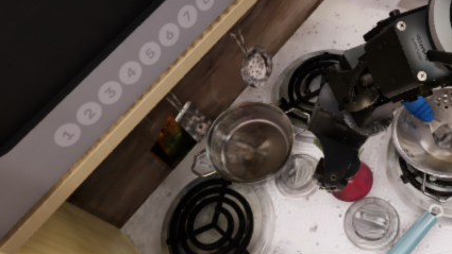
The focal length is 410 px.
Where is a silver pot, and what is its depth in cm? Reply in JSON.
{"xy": [262, 156], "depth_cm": 47.5}
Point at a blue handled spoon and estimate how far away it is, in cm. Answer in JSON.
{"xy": [446, 136], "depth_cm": 39.8}
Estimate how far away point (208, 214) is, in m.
0.467
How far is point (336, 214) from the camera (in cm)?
42.7
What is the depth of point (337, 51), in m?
0.527
